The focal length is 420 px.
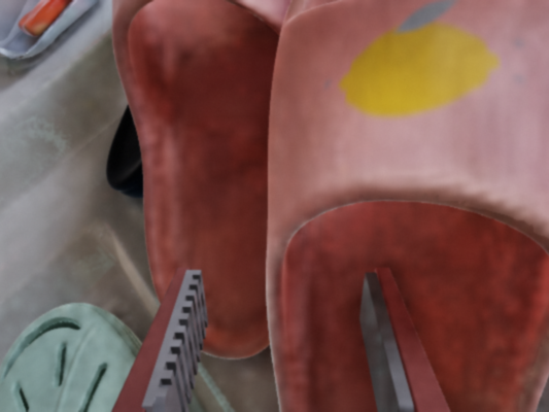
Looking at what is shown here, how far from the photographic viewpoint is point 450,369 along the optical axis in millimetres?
139

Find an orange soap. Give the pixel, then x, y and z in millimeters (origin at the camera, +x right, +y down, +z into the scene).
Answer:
[33,24], at (-193, -146, 341)

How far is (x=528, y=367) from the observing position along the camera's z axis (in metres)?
0.112

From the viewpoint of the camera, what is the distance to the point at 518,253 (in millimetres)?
133

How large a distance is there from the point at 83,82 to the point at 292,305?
0.285 m

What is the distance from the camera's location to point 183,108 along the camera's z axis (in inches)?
8.76

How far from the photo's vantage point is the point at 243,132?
21.8cm

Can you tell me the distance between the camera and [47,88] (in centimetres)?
33.3

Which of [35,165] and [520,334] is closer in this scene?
[520,334]

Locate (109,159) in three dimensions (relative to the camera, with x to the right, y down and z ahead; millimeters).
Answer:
(-121, -34, 309)

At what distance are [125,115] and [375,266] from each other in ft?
0.802

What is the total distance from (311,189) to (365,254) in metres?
0.065

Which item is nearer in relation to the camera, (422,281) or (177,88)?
(422,281)

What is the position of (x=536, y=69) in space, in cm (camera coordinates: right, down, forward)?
(5.8, -3.0, 9.0)

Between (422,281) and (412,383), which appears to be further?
(422,281)

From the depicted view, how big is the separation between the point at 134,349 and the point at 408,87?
0.209 metres

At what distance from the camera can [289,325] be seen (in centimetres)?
14.9

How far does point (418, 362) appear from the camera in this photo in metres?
0.086
